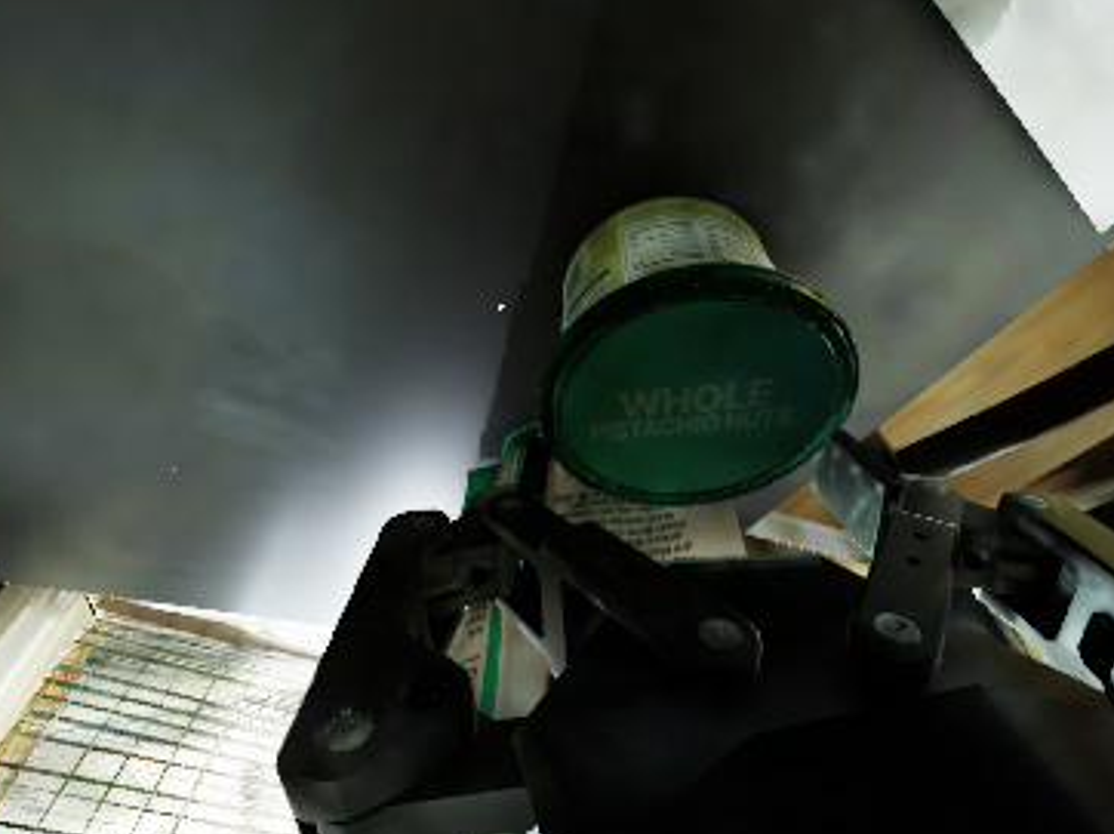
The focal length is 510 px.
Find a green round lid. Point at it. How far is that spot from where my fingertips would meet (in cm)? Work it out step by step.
Where the fingertips would meet: pixel (680, 445), depth ≈ 17.3 cm
Green round lid: pixel (635, 407), depth ≈ 14.2 cm
Ahead = object depth - fingertip depth = 14.2 - 17.3 = -3.1 cm
Right of the fingertips ≈ -1.7 cm
Down from the fingertips ≈ -1.3 cm
Distance = sqrt(ahead^2 + right^2 + down^2) = sqrt((-3.1)^2 + (-1.7)^2 + (-1.3)^2) = 3.8 cm
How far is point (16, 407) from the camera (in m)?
0.240
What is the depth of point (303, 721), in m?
0.065
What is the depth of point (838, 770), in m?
0.039
